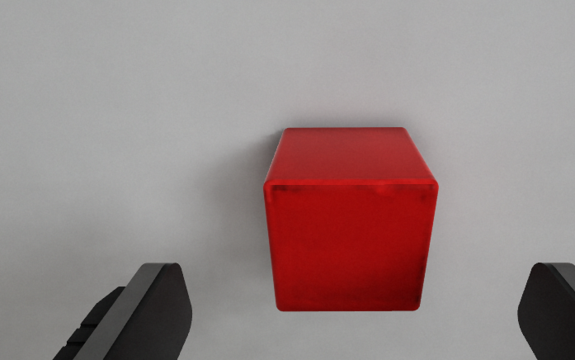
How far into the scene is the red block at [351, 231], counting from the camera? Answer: 94 mm.
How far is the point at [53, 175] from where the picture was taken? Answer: 154 mm.
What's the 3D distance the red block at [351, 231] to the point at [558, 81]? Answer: 94 mm.
